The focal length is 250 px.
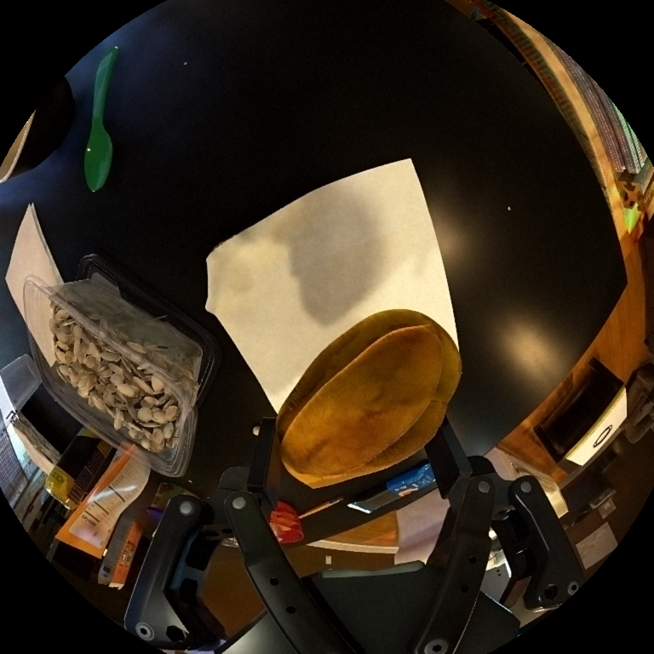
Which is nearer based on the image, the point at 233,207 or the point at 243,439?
the point at 233,207

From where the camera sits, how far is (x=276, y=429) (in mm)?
101

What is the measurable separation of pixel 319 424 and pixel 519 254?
7.55 inches

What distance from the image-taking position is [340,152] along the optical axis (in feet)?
0.418

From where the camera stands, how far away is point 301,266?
15.7 centimetres

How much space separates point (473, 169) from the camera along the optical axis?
0.416 feet

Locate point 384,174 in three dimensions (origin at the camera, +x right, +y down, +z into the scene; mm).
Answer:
(35, -92, 129)

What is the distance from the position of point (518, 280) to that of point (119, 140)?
34.0 cm

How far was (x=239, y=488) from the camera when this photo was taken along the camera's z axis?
0.075 m

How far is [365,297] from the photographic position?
0.548ft

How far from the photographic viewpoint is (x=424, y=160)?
0.127 m

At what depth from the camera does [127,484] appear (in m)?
0.206

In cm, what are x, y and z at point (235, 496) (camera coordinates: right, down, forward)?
(-3.0, 5.5, 6.5)

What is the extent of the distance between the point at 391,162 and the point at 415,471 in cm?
31.2

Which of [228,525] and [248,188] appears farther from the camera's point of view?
[248,188]

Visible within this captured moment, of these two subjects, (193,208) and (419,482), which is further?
(419,482)

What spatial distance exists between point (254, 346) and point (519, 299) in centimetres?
22.3
